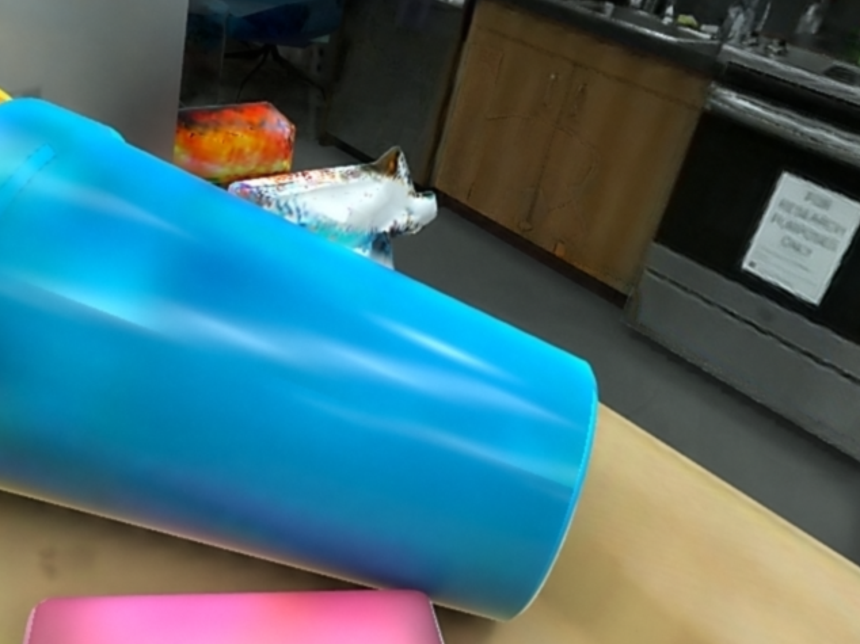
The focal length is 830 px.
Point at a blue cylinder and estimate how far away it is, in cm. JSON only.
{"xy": [170, 326], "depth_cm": 16.1}
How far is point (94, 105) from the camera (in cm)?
29.2
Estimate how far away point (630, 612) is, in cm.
21.0
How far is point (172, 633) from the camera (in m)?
0.154
